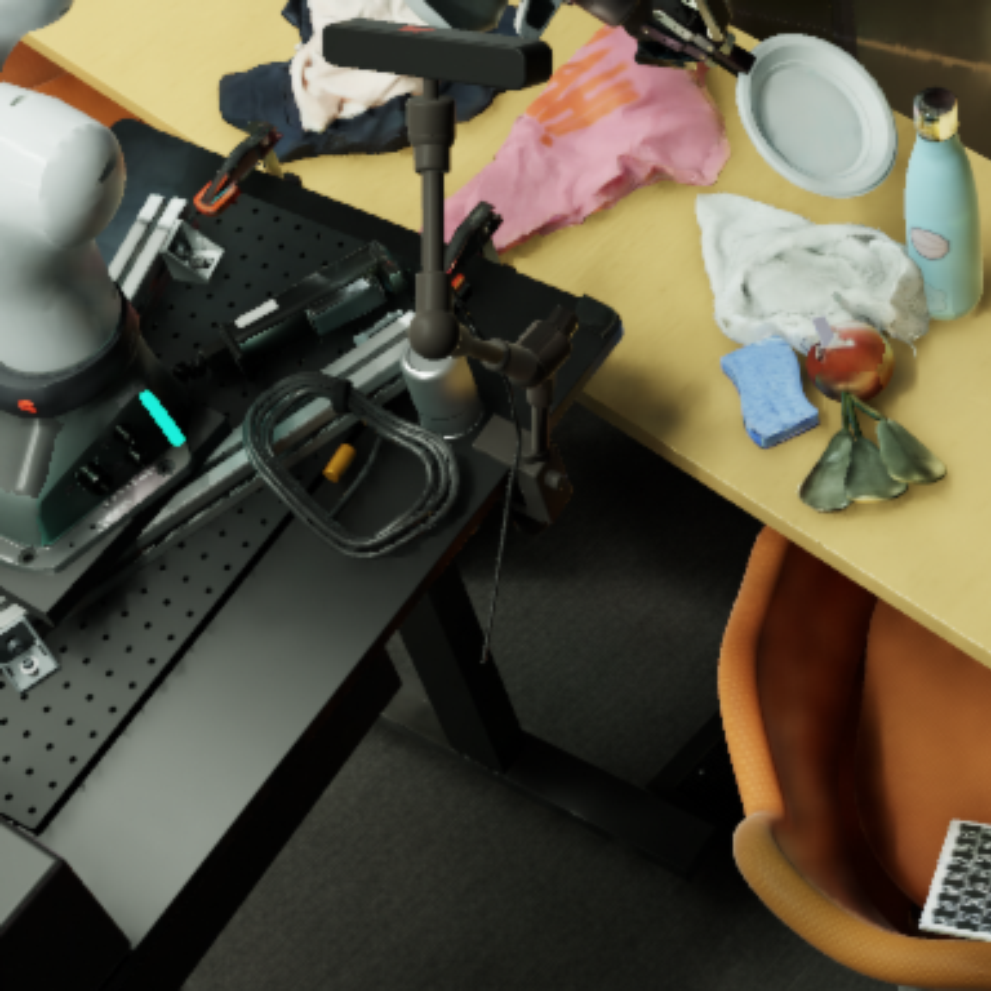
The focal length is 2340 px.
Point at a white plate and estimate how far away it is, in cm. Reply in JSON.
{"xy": [824, 148], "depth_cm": 220.8}
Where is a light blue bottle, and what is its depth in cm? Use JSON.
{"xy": [945, 202], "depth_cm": 209.0}
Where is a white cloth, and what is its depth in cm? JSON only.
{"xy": [778, 272], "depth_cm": 221.3}
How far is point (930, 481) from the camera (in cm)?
209.5
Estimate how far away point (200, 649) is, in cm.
192.3
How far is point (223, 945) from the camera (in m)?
2.789
